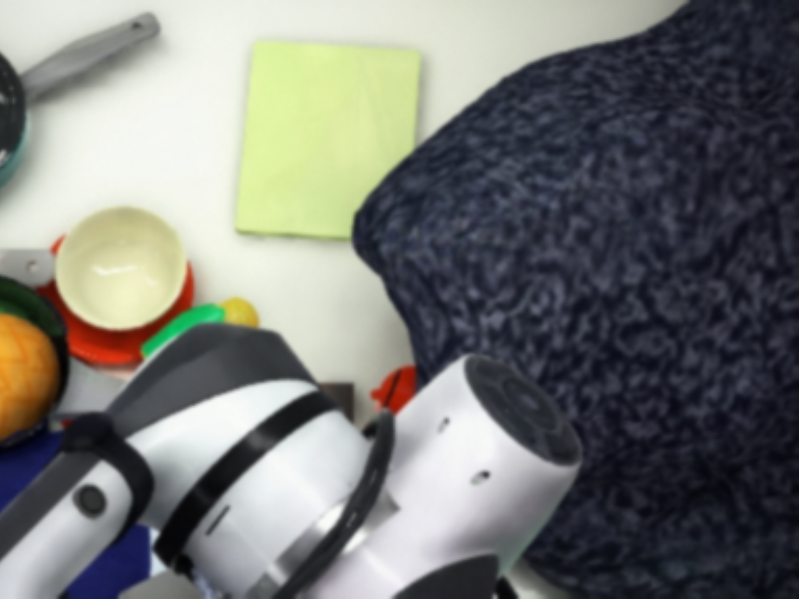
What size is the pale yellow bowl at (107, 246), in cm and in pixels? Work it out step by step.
True size: about 8.1 cm
Edge pixels: (56, 268), (186, 268)
Size in pixels = 186 - 56 = 130 px
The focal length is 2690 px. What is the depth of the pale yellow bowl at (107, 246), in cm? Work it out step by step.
Depth = focal length * true size / size in pixels = 2690 * 8.1 / 130 = 167.6 cm
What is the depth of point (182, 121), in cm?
174.5
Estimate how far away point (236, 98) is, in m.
1.749
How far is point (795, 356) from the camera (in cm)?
154.5
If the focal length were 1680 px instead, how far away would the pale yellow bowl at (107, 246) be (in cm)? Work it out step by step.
Depth = focal length * true size / size in pixels = 1680 * 8.1 / 130 = 104.7 cm
